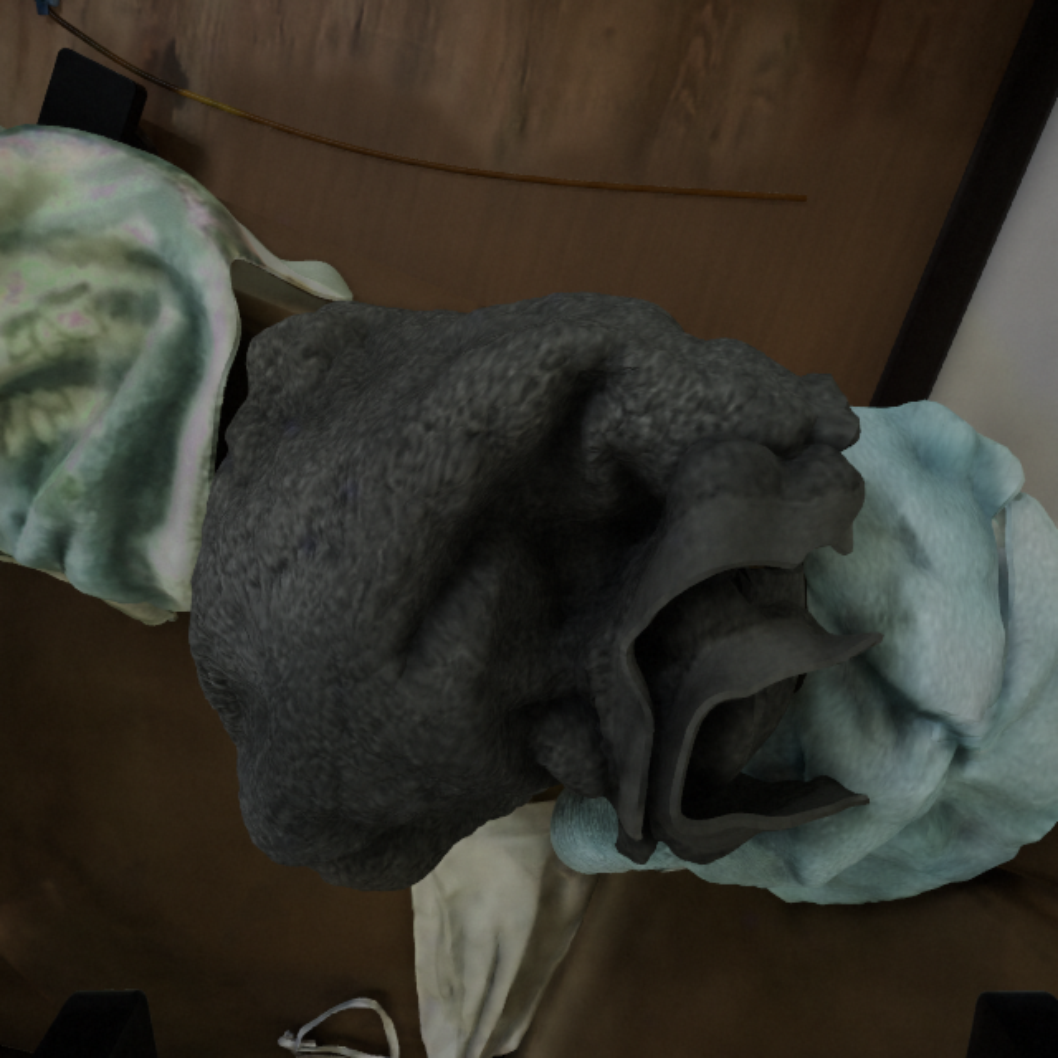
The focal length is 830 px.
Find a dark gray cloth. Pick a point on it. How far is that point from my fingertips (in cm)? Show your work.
Where the fingertips would meet: pixel (556, 957), depth ≈ 10.2 cm
Dark gray cloth: pixel (577, 526), depth ≈ 23.2 cm
Ahead = object depth - fingertip depth = 23.2 - 10.2 = 13.0 cm
Right of the fingertips ≈ 1.0 cm
Down from the fingertips ≈ -5.3 cm
Total distance = √(ahead² + right² + down²) = √(13.0² + 1.0² + (-5.3)²) = 14.1 cm
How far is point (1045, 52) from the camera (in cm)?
82.9
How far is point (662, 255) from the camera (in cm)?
93.5
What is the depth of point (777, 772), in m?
0.291
